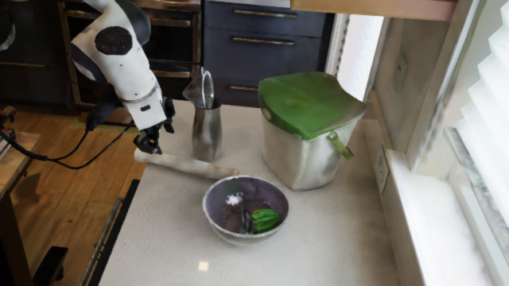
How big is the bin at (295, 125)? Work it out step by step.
Real span ≈ 30.9 cm
Edges: (309, 71), (320, 187)
Span in the image = √((320 - 309)² + (187 - 71)²) = 117 px
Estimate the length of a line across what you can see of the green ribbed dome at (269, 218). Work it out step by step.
Real span ≈ 6.1 cm
Edges: (253, 223), (279, 216)
Span in the image = √((279 - 253)² + (223 - 216)²) = 27 px
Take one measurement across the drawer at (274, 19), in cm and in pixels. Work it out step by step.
Real span ≈ 64.4 cm
Edges: (204, 13), (323, 24)
Span in the image = √((323 - 204)² + (24 - 13)²) = 120 px
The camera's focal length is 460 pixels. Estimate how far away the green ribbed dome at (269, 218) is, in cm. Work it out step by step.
Distance from the camera = focal length · real span / span in the image = 460 · 6.1 / 27 = 103.9 cm
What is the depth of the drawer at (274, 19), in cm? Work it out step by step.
Distance from the camera = focal length · real span / span in the image = 460 · 64.4 / 120 = 246.9 cm
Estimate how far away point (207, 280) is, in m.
0.955
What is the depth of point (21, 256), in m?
1.538
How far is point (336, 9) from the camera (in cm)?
87.9
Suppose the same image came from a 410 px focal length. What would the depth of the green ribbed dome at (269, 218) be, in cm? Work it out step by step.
Distance from the camera = focal length · real span / span in the image = 410 · 6.1 / 27 = 92.6 cm
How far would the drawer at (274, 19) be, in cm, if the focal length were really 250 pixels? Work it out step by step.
Distance from the camera = focal length · real span / span in the image = 250 · 64.4 / 120 = 134.2 cm
